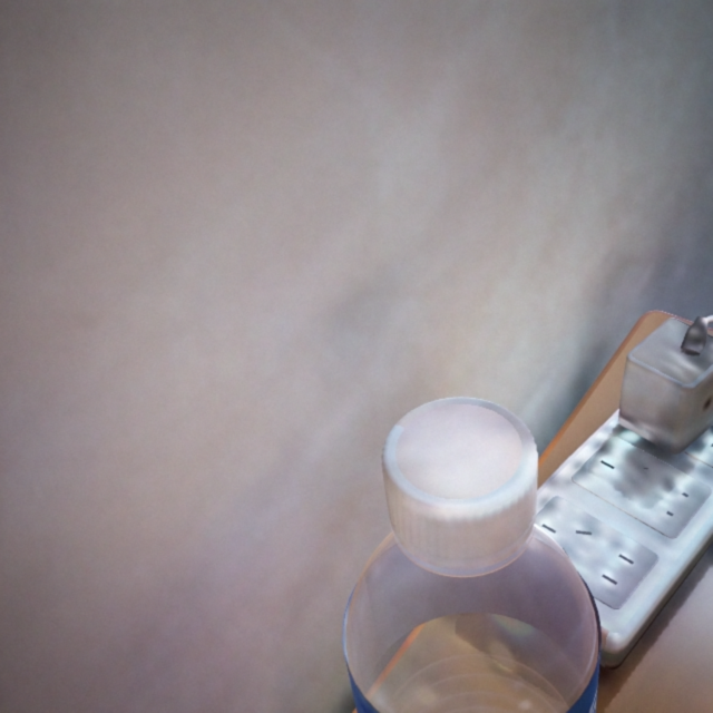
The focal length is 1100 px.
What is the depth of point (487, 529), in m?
0.226
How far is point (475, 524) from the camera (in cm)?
22.4
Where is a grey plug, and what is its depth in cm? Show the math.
Pixel: (652, 391)
Opposite edges: (665, 320), (665, 449)
Size in pixels = 449 - 320 = 129 px
Real size ≈ 5.6 cm
Distance = focal length · real size / size in pixels = 1100 · 5.6 / 129 = 47.8 cm
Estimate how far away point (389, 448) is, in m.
0.235
